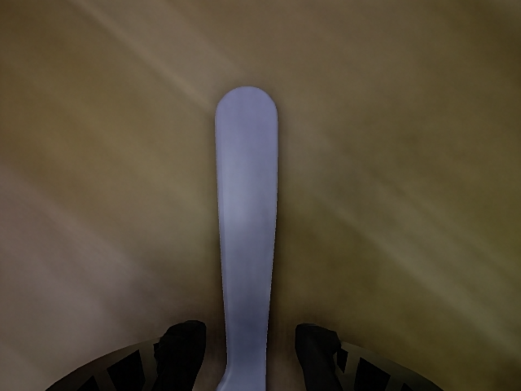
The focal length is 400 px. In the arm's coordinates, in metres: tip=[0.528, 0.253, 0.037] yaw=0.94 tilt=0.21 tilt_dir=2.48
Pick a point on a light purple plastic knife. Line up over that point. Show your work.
Light purple plastic knife: pixel (248, 231)
Where the gripper would land: (242, 345)
Offset right in the picture ≈ 0.001 m
Offset up in the picture ≈ 0.034 m
Picture right, in the arm's axes = (cos(yaw), sin(yaw)) = (cos(0.94), sin(0.94)) = (0.590, 0.808)
Picture up, in the arm's axes = (-sin(yaw), cos(yaw)) = (-0.808, 0.590)
Move = offset right × picture right + offset up × picture up = 0.001 × (0.590, 0.808) + 0.034 × (-0.808, 0.590) = (-0.027, 0.021) m
Goal = tip + move = (0.528, 0.253) + (-0.027, 0.021) = (0.501, 0.274) m
Length of the move = √((-0.027)² + 0.021²) = 0.034 m
Lined up before the move (within 0.02 m)? 0.034 ≥ 0.02, so no
